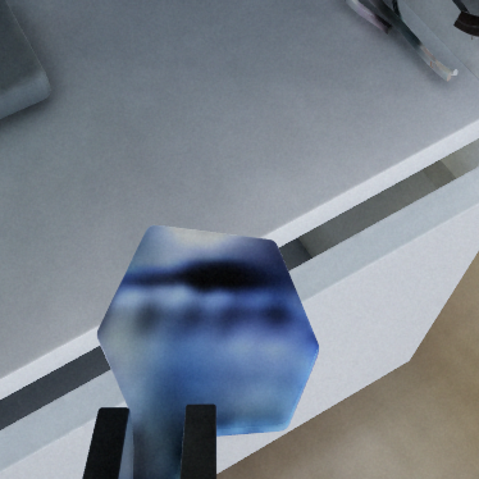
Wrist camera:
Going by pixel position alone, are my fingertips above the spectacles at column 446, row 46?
no

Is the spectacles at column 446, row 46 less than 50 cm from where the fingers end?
yes

